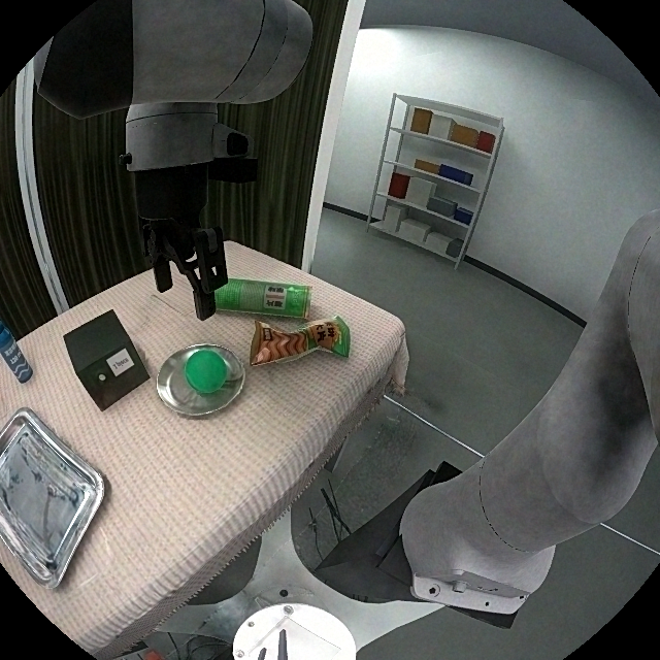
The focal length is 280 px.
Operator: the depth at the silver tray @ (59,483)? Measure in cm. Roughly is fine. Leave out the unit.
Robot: 20
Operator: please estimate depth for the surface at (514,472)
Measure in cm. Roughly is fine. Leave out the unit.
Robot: 14
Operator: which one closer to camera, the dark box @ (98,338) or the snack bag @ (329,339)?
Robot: dark box
